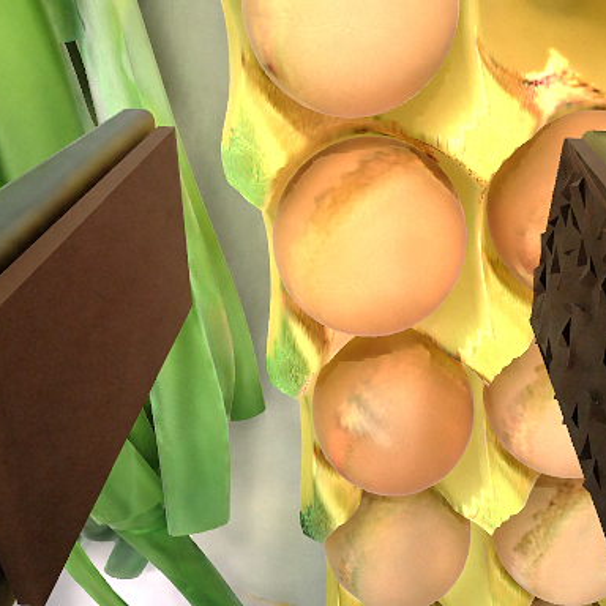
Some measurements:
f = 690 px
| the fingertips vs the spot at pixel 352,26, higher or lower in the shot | lower |
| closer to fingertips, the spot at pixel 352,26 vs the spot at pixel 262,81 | spot at pixel 352,26 |
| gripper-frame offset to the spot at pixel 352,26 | left: 0.3 cm, up: 1.7 cm, forward: 4.7 cm |
